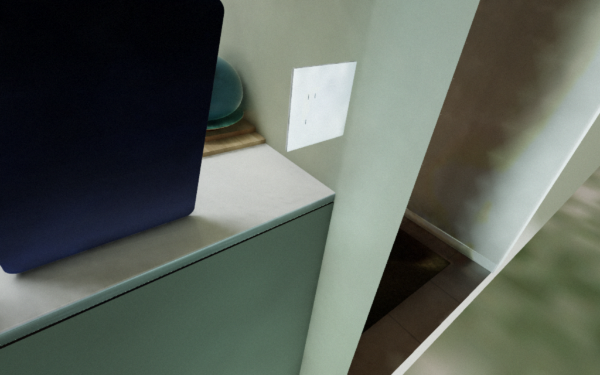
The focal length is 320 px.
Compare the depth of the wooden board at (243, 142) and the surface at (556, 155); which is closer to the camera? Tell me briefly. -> The wooden board at (243, 142), I think.
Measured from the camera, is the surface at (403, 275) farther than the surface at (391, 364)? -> yep
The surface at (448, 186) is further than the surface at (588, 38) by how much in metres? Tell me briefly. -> by 0.61 m
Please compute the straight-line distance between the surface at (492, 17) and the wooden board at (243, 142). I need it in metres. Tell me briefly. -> About 1.37 m, straight-line.
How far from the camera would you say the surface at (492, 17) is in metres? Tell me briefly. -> 1.40 m or so.
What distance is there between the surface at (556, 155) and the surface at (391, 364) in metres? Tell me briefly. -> About 1.13 m, straight-line.
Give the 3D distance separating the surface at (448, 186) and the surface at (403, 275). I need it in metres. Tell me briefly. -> Estimated: 0.58 m.
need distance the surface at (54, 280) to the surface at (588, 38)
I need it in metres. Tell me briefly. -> Roughly 1.73 m in a straight line.
